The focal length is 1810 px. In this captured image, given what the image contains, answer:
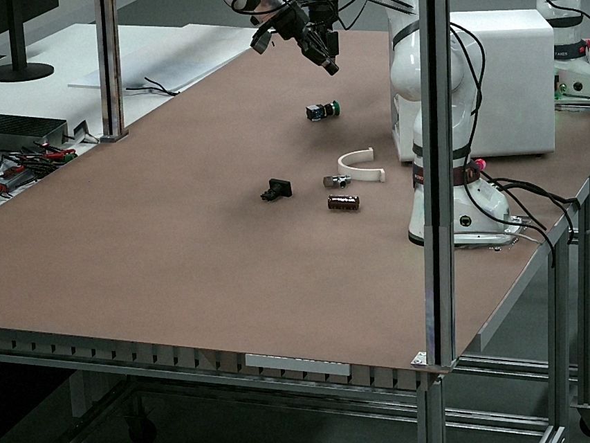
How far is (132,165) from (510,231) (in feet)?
3.420

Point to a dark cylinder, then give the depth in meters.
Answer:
(348, 203), 3.772 meters

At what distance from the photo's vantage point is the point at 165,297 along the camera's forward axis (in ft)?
10.996

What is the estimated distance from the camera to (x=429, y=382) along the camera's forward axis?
300.0cm

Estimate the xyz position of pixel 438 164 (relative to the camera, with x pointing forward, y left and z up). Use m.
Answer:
(2.861, -0.227, 0.090)

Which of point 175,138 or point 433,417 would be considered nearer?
point 433,417

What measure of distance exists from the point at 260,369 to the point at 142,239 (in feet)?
2.186

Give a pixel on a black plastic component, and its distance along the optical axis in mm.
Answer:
(282, 189), 3890 mm

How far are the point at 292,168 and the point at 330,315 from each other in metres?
0.922

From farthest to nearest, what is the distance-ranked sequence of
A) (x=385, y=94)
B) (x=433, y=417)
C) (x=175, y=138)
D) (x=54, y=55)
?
(x=54, y=55) → (x=385, y=94) → (x=175, y=138) → (x=433, y=417)

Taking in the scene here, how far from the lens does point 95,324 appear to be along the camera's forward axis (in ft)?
10.617

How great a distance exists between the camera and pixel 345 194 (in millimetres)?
3896

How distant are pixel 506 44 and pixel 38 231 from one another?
3.628 ft

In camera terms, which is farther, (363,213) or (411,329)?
(363,213)

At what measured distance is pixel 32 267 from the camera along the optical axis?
354.3 centimetres

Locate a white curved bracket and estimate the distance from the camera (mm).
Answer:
[356, 158], 4111 mm

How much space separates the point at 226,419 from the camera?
460.7 centimetres

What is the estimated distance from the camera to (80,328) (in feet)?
10.575

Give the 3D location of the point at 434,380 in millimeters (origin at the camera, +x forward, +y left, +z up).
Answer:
(3028, -234, -266)

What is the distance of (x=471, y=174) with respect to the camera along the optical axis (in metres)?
3.526
